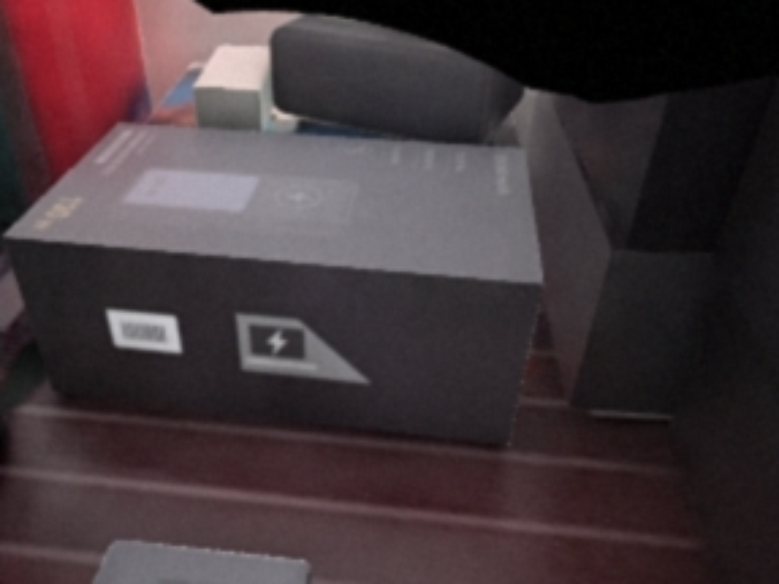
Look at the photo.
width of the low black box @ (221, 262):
12.2 centimetres
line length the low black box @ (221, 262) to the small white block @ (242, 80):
12.3 centimetres
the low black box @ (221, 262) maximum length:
18.2 centimetres
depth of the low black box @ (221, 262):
23.5 centimetres
